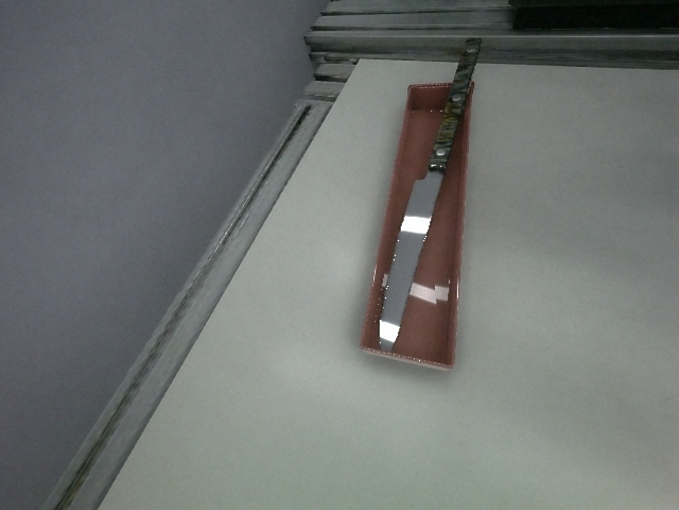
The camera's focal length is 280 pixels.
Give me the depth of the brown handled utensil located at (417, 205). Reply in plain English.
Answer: The brown handled utensil located at (417, 205) lies at roughly 0.181 m from the camera.
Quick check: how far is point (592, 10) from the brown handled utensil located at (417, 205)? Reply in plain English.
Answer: The distance from point (592, 10) to the brown handled utensil located at (417, 205) is 0.236 m.
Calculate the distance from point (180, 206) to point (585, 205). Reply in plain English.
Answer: Straight-line distance, point (180, 206) to point (585, 205): 0.302 m.
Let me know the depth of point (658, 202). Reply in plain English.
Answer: Measured from the camera, point (658, 202) is 0.164 m away.
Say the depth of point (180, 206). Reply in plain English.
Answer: Looking through the camera, point (180, 206) is about 0.246 m away.
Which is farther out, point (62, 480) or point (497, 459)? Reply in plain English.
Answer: Depth comparison of point (62, 480) and point (497, 459): the farther is point (62, 480).
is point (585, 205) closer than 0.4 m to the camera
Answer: yep
